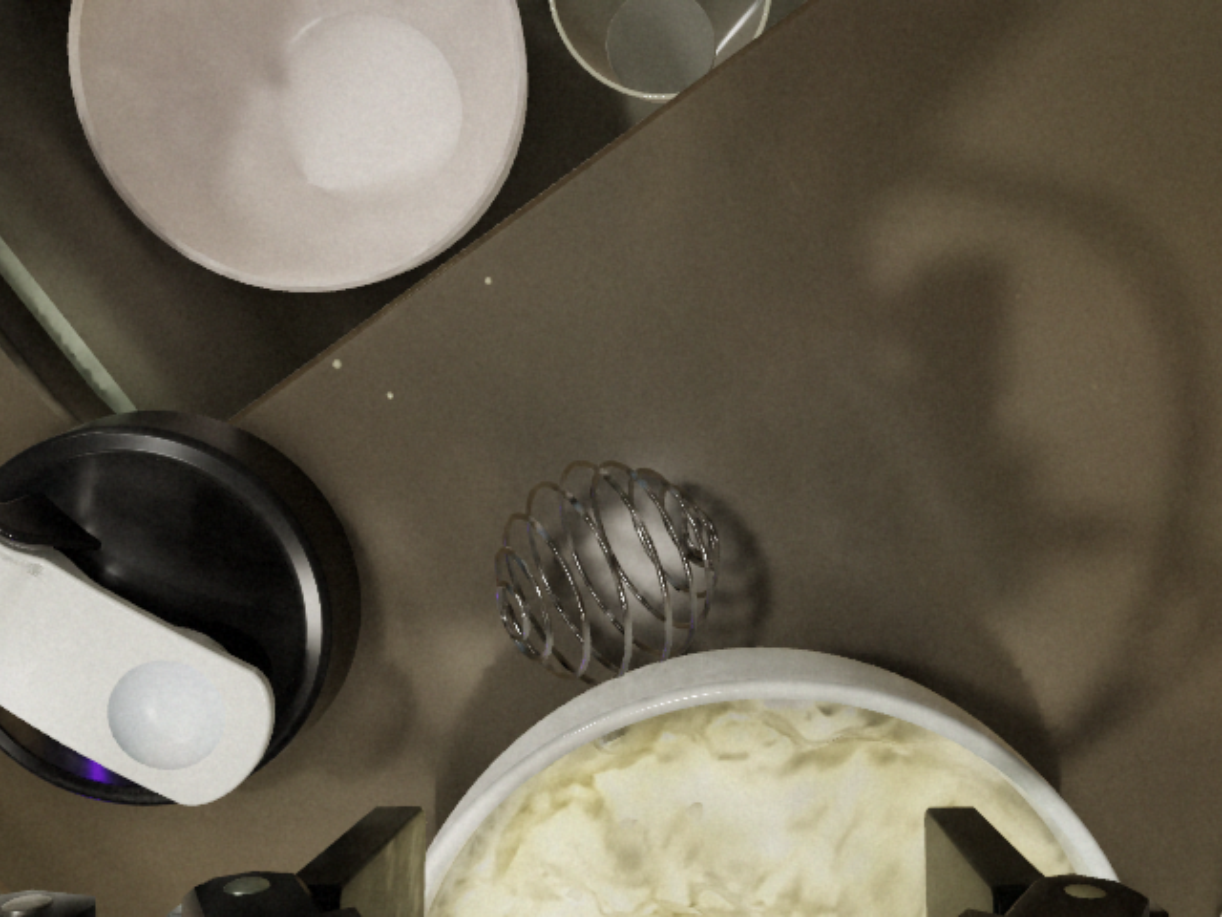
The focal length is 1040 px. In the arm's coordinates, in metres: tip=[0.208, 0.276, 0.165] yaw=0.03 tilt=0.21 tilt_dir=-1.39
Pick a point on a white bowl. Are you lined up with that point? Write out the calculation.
White bowl: at (537, 744)
Spot straight below the gripper: (675, 700)
Offset right in the image ≈ -0.028 m
Offset up in the image ≈ -0.003 m
Image right, in the arm's axes = (cos(yaw), sin(yaw)) = (cos(0.03), sin(0.03)) = (1.000, 0.030)
Image up, in the arm's axes = (-sin(yaw), cos(yaw)) = (-0.030, 1.000)
Move = offset right × image right + offset up × image up = -0.028 × (1.000, 0.030) + (-0.003) × (-0.030, 1.000) = (-0.028, -0.004) m
New position = tip + move = (0.208, 0.276) + (-0.028, -0.004) = (0.180, 0.272) m
Length of the move = √((-0.028)² + (-0.004)²) = 0.028 m
Lined up (within 0.02 m)? 0.028 ≥ 0.02, so no
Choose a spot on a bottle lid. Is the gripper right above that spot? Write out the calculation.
Bottle lid: at (207, 545)
Spot straight below the gripper: (675, 700)
Offset right in the image ≈ -0.107 m
Offset up in the image ≈ 0.029 m
Image right, in the arm's axes = (cos(yaw), sin(yaw)) = (cos(0.03), sin(0.03)) = (1.000, 0.030)
Image up, in the arm's axes = (-sin(yaw), cos(yaw)) = (-0.030, 1.000)
Move = offset right × image right + offset up × image up = -0.107 × (1.000, 0.030) + 0.029 × (-0.030, 1.000) = (-0.108, 0.026) m
New position = tip + move = (0.208, 0.276) + (-0.108, 0.026) = (0.100, 0.302) m
Length of the move = √((-0.108)² + 0.026²) = 0.111 m
Lined up (within 0.02 m)? 0.111 ≥ 0.02, so no
